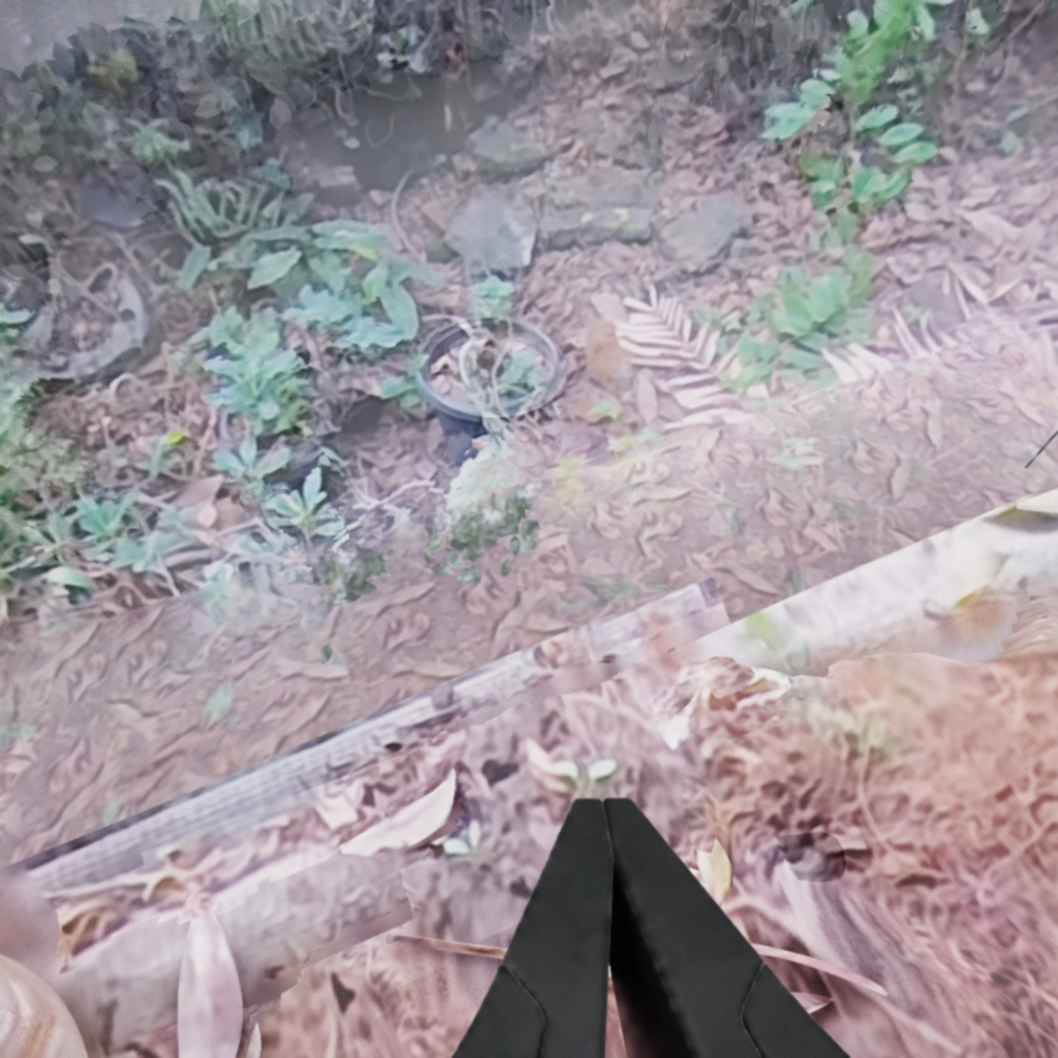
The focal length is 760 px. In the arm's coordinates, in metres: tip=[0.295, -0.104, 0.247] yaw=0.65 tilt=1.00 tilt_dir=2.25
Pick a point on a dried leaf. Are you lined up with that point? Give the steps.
Dried leaf: at (717, 868)
Spot straight below the gripper: (585, 993)
Gap right in the picture ≈ 0.053 m
Gap up in the picture ≈ 0.042 m
Picture right, in the arm's axes = (cos(yaw), sin(yaw)) = (cos(0.65), sin(0.65)) = (0.796, 0.605)
Picture up, in the arm's axes = (-sin(yaw), cos(yaw)) = (-0.605, 0.796)
Move = gap right × picture right + gap up × picture up = 0.053 × (0.796, 0.605) + 0.042 × (-0.605, 0.796) = (0.017, 0.065) m
Target = tip + move = (0.295, -0.104) + (0.017, 0.065) = (0.312, -0.039) m
Distance to move = √(0.017² + 0.065²) = 0.067 m
Lined up (within 0.02 m)? 0.067 ≥ 0.02, so no
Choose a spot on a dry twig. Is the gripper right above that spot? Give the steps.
Dry twig: at (399, 941)
Spot straight below the gripper: (585, 993)
Gap right in the picture ≈ -0.072 m
Gap up in the picture ≈ 0.019 m
Picture right, in the arm's axes = (cos(yaw), sin(yaw)) = (cos(0.65), sin(0.65)) = (0.796, 0.605)
Picture up, in the arm's axes = (-sin(yaw), cos(yaw)) = (-0.605, 0.796)
Move = gap right × picture right + gap up × picture up = -0.072 × (0.796, 0.605) + 0.019 × (-0.605, 0.796) = (-0.069, -0.028) m
Target = tip + move = (0.295, -0.104) + (-0.069, -0.028) = (0.226, -0.132) m
Distance to move = √((-0.069)² + (-0.028)²) = 0.074 m
Lined up (within 0.02 m)? 0.074 ≥ 0.02, so no
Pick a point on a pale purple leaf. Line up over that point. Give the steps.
Pale purple leaf: at (203, 1037)
Spot straight below the gripper: (585, 993)
Gap right in the picture ≈ -0.149 m
Gap up in the picture ≈ -0.011 m
Picture right, in the arm's axes = (cos(yaw), sin(yaw)) = (cos(0.65), sin(0.65)) = (0.796, 0.605)
Picture up, in the arm's axes = (-sin(yaw), cos(yaw)) = (-0.605, 0.796)
Move = gap right × picture right + gap up × picture up = -0.149 × (0.796, 0.605) + (-0.011) × (-0.605, 0.796) = (-0.112, -0.099) m
Target = tip + move = (0.295, -0.104) + (-0.112, -0.099) = (0.183, -0.203) m
Distance to move = √((-0.112)² + (-0.099)²) = 0.149 m
Lined up before the move (within 0.02 m)? 0.149 ≥ 0.02, so no
